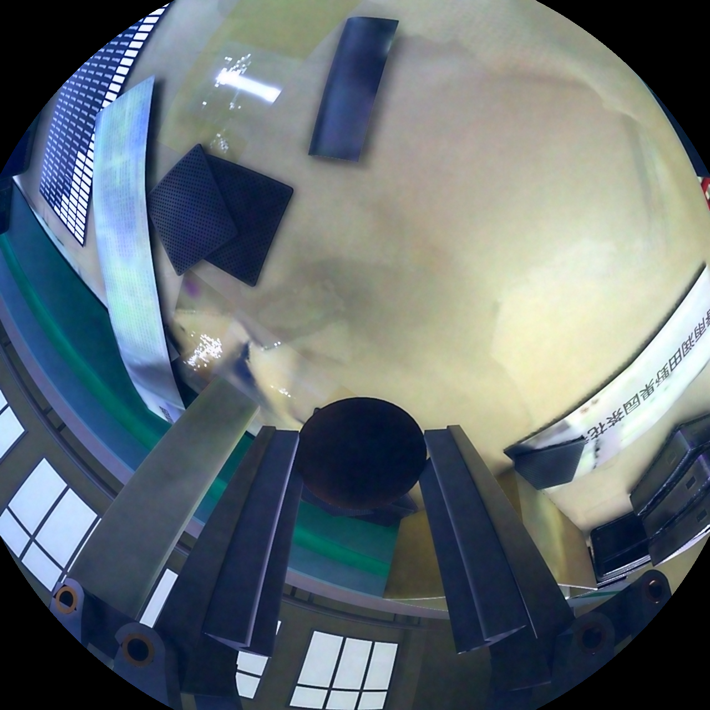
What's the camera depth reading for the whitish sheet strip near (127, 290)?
approx. 0.144 meters
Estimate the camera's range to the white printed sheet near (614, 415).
approx. 0.119 meters
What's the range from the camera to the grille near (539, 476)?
approx. 0.156 meters
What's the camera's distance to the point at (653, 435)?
approx. 0.119 meters
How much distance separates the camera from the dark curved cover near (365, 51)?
approx. 0.057 meters
